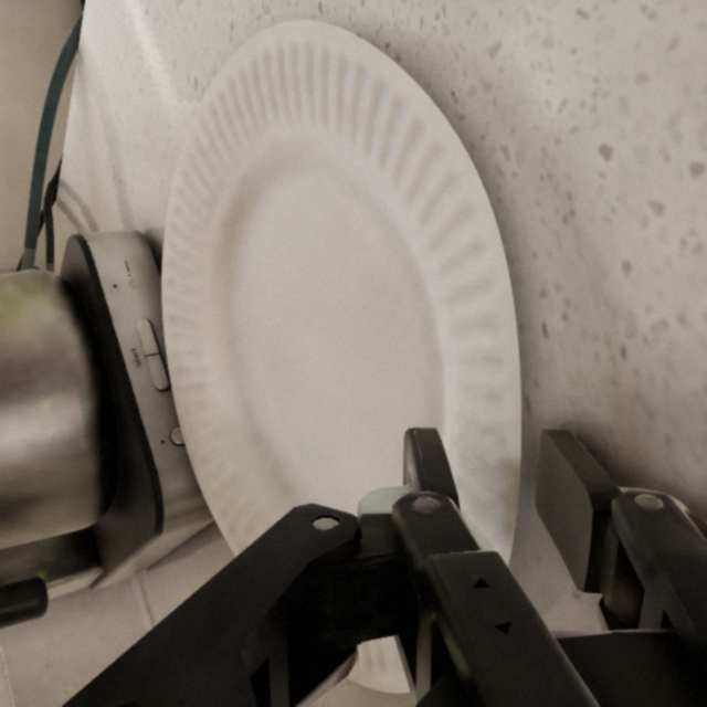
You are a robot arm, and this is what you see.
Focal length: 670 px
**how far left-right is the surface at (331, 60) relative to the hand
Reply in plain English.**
35 mm left or so.

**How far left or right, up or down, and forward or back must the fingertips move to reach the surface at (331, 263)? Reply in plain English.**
Move the gripper 35 mm left, 38 mm up and 78 mm forward.

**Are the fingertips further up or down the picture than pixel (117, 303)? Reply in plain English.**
The fingertips are further down in the picture.

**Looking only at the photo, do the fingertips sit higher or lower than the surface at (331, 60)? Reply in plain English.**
In the photo, the fingertips appear lower than the surface at (331, 60).

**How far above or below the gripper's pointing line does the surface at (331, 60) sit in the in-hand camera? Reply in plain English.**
The surface at (331, 60) is 100 mm up.

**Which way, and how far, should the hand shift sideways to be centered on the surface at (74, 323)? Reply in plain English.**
Approximately 169 mm left.

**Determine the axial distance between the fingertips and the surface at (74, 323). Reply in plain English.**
Close to 191 mm.

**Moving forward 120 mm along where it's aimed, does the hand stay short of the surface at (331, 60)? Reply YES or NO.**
NO.

